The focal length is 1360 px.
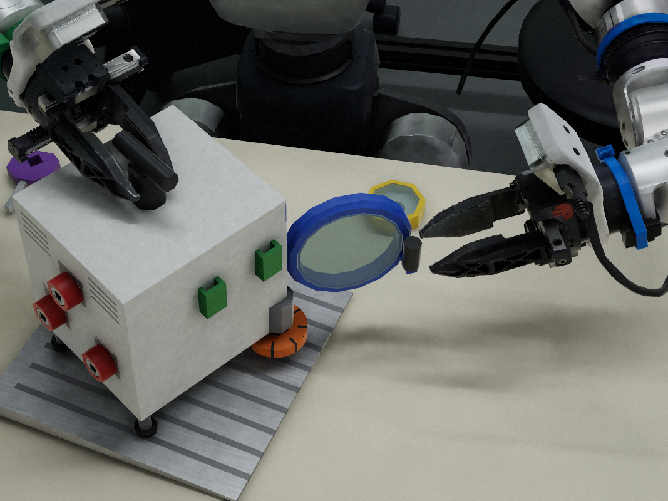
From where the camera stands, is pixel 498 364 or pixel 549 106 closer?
pixel 498 364

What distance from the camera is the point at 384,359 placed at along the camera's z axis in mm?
1006

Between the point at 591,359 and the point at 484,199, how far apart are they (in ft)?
0.50

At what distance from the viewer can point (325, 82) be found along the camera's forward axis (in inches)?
50.68

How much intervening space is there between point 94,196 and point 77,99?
0.209 ft

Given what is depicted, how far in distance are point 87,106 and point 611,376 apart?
1.371 ft

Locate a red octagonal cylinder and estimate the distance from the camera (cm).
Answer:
[71,292], 87.6 cm

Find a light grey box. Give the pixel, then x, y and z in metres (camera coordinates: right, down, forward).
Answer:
(198, 253), at (-0.085, 0.002, 0.859)

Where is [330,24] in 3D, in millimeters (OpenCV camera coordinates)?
(-3, -200, 1205)

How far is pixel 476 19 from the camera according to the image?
2.49 metres

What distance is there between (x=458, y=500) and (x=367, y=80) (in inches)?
19.71

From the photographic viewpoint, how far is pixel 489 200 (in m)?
0.94

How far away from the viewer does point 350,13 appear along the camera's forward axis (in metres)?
1.19

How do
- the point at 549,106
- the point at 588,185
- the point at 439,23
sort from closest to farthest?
the point at 588,185 → the point at 549,106 → the point at 439,23

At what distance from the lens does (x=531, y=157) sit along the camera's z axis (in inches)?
34.48

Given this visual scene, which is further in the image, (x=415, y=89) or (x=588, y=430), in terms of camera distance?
(x=415, y=89)

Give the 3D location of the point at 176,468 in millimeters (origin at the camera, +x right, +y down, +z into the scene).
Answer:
(-108, 150, 939)

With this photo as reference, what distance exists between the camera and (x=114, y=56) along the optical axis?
2024 millimetres

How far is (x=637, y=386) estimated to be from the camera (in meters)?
0.98
